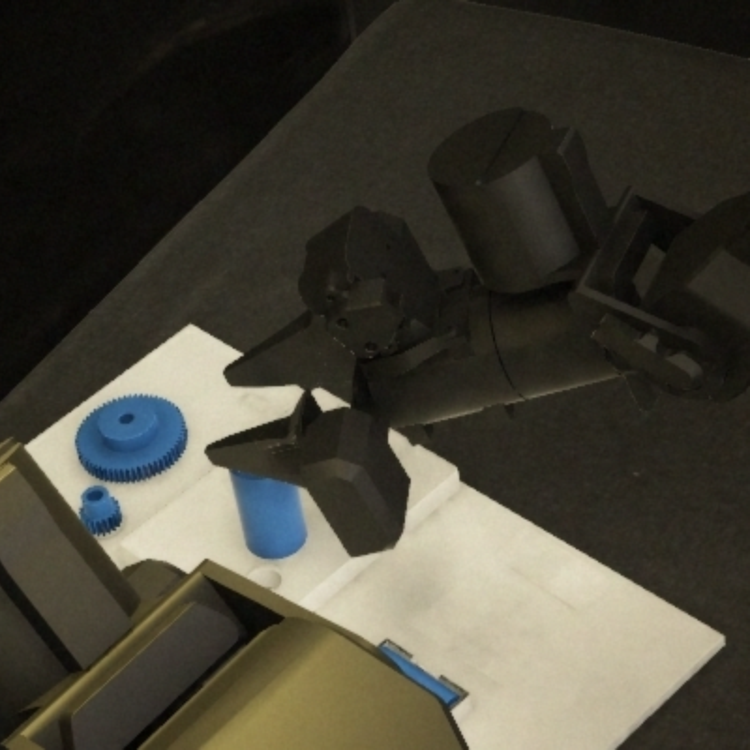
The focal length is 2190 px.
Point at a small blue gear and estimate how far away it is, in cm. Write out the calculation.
Pixel: (94, 507)
Opposite edges: (91, 487), (106, 532)
Span in pixels = √((106 − 91)² + (532 − 487)²) = 47 px
True span ≈ 2.5 cm
Depth = focal length × true span / span in pixels = 2190 × 2.5 / 47 = 116.5 cm
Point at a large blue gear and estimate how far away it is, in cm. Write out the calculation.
Pixel: (119, 454)
Opposite edges: (75, 438), (187, 438)
Span in pixels = 187 − 75 = 112 px
True span ≈ 6.3 cm
Depth = focal length × true span / span in pixels = 2190 × 6.3 / 112 = 123.2 cm
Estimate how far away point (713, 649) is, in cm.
104.3
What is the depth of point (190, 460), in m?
1.206
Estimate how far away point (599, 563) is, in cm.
109.5
